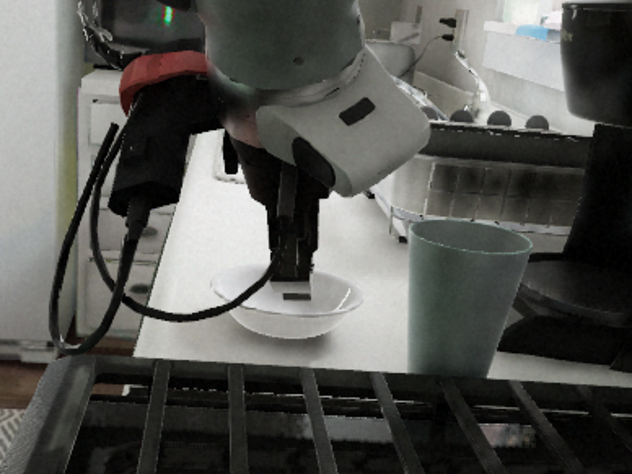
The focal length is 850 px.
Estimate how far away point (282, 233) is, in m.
0.465
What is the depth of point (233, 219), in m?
1.105
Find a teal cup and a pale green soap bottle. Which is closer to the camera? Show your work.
Teal cup: at (445, 316), depth ≈ 60.1 cm
Pale green soap bottle: at (528, 2), depth ≈ 169.8 cm
Comparison: 60.1 < 169.8
Closer to the camera: teal cup
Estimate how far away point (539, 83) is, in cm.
157.3
